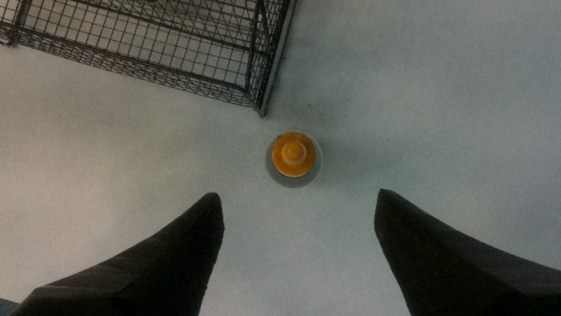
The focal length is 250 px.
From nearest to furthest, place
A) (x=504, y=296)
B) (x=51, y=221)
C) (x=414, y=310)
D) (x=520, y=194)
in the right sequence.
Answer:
(x=504, y=296) < (x=414, y=310) < (x=520, y=194) < (x=51, y=221)

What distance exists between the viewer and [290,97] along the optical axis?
0.331 metres

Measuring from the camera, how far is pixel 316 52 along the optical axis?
1.093ft

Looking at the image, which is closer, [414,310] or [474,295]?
[474,295]

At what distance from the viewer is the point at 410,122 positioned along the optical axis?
322 mm

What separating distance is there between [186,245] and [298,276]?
0.272m

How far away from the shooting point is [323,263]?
0.316 m

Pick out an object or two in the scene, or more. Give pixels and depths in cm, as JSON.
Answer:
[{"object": "black wire rack", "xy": [287, 38], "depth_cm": 33.2}]

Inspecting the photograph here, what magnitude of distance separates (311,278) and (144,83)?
1.083ft

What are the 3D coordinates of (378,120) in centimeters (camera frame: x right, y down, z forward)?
(12.6, -4.8, 32.4)

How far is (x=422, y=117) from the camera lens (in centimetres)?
32.2

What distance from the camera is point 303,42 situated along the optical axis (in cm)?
33.5

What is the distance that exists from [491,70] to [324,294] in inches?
14.06

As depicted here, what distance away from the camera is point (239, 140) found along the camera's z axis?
0.331 metres

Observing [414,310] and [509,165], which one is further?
[509,165]

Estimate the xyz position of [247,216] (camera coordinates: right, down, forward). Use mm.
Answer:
(-42, 74, 324)

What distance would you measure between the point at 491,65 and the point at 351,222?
0.272m

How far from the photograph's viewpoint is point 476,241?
0.073m
